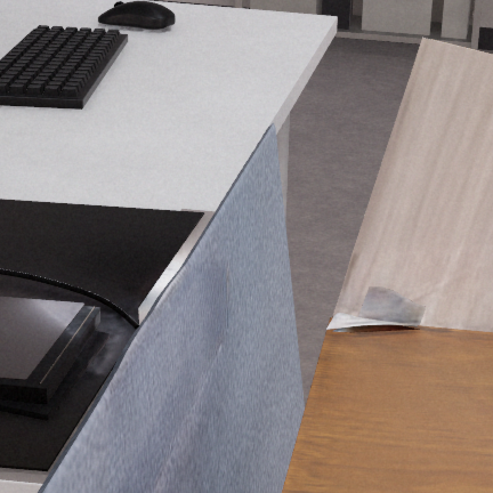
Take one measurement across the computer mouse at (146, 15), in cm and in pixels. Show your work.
Actual span ≈ 10.8 cm
Edge pixels: (100, 15), (174, 15)
Span in the image = 174 - 100 = 74 px
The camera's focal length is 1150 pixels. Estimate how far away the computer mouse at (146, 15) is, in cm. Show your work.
Distance from the camera = focal length * actual span / span in the image = 1150 * 10.8 / 74 = 167.8 cm
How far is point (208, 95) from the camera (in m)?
1.39
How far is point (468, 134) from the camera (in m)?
0.81
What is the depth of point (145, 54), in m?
1.56
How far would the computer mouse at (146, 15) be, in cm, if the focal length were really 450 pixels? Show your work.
Distance from the camera = focal length * actual span / span in the image = 450 * 10.8 / 74 = 65.7 cm
